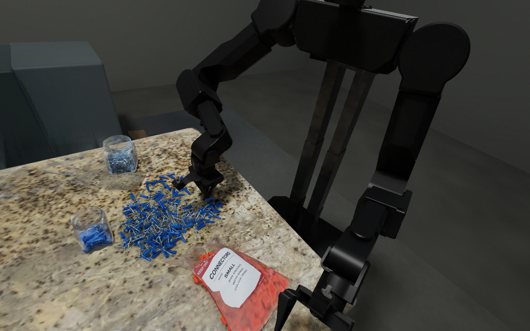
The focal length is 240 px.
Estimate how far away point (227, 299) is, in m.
0.537
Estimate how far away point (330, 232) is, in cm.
144.4
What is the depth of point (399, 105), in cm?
56.2
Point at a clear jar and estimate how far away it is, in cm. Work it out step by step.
Location: (86, 233)
Edges: (83, 207), (99, 249)
Apparent size = √((99 − 83)² + (249 − 207)²) = 45 px
Actual size ≈ 11.6 cm
Distance from the camera = focal length × actual size ÷ apparent size = 240 × 11.6 ÷ 45 = 61.9 cm
